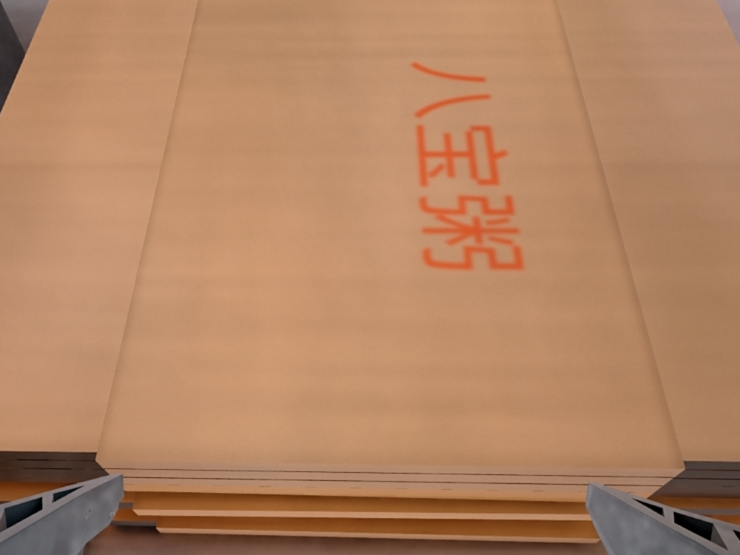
required vertical end effector shift to the point at x=488, y=247, wrist frame (metres; positive means down) ... -0.033
claw tip to the brown cardboard box at x=503, y=480 distance (metres) ... 0.065
tool-frame planar TCP move to the point at x=606, y=380 (metres; positive means left and down) ... -0.065, -0.002
the point at x=606, y=380 approach depth from the fingertips (metres) ... 0.056
